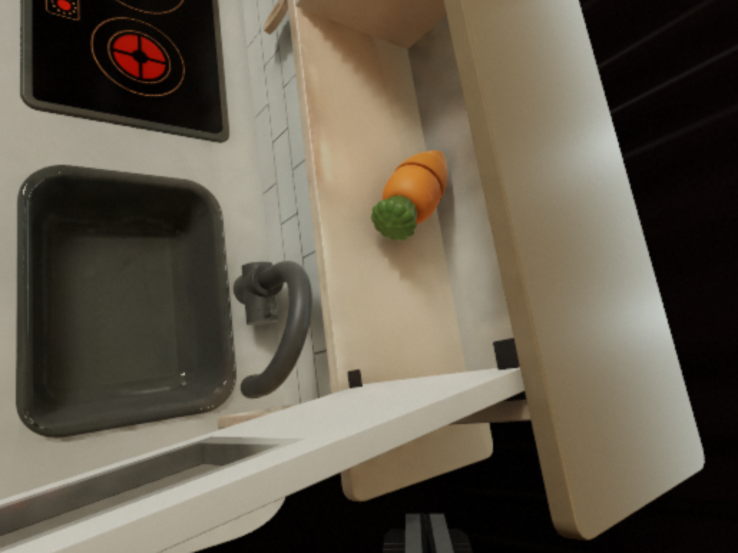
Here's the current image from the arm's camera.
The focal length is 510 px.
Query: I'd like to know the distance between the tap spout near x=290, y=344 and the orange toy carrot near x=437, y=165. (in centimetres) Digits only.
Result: 19.3
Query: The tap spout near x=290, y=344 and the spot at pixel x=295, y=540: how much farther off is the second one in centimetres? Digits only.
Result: 66.5
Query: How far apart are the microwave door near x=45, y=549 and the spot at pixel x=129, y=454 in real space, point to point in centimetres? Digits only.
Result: 39.3
